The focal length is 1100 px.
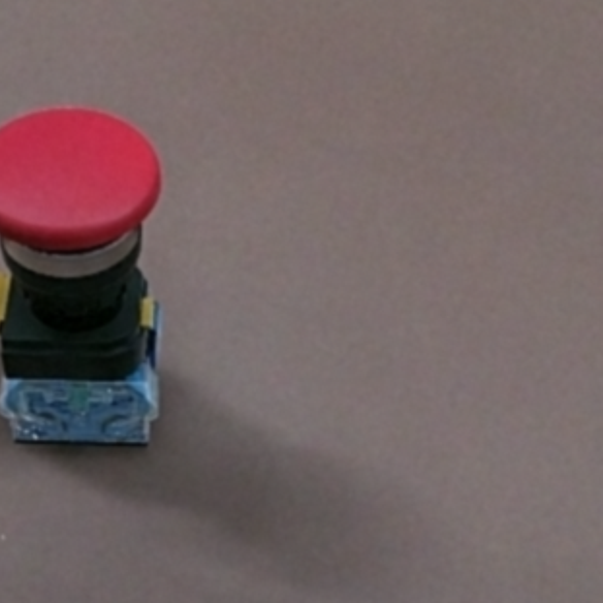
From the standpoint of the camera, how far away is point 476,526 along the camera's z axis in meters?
0.261

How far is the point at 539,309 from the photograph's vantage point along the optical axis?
0.310 meters

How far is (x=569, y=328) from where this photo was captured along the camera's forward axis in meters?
0.306

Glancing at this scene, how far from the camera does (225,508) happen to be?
0.844 ft

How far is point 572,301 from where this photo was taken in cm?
31.3

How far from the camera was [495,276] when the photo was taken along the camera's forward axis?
31.7 cm

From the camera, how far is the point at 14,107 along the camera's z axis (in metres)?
0.346

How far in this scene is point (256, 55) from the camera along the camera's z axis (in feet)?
1.229

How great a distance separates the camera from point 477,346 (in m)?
0.299
